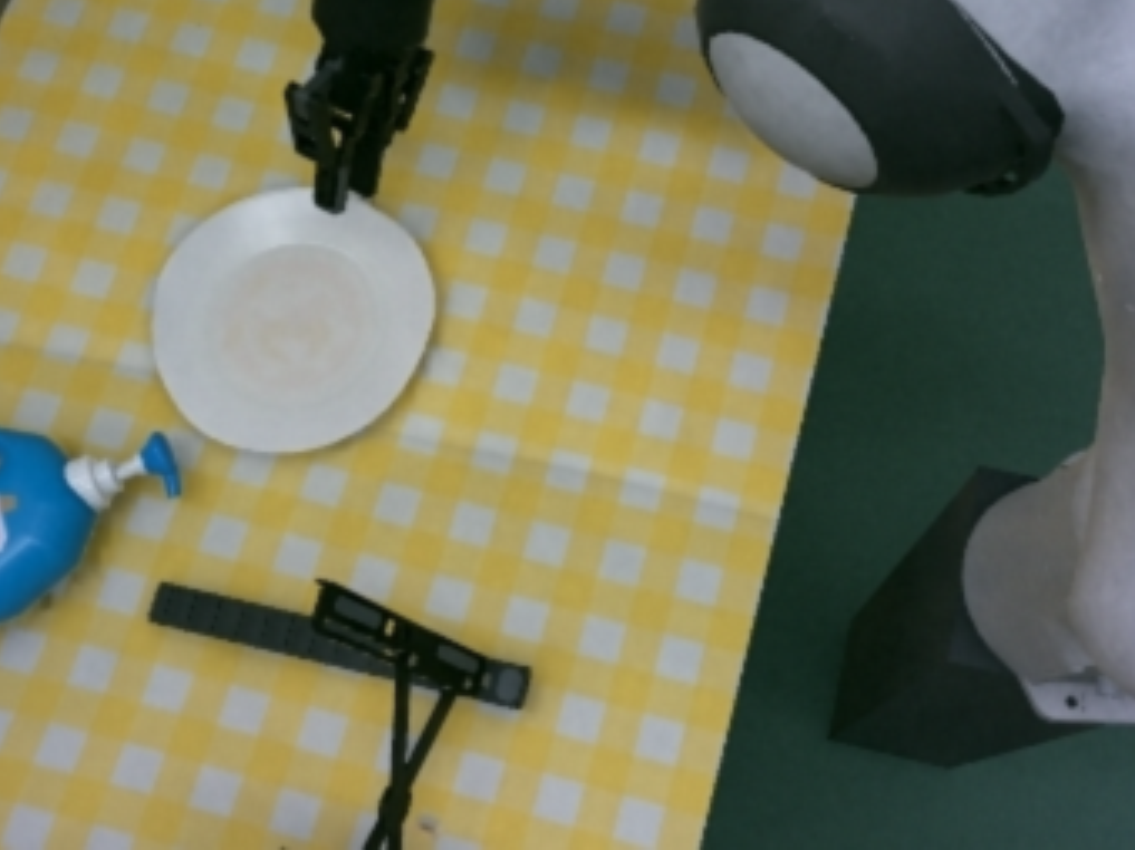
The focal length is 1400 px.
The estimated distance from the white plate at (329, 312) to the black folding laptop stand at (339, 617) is 13.1in.
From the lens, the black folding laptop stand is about 30.1in away.
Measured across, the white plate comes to 8.0in.
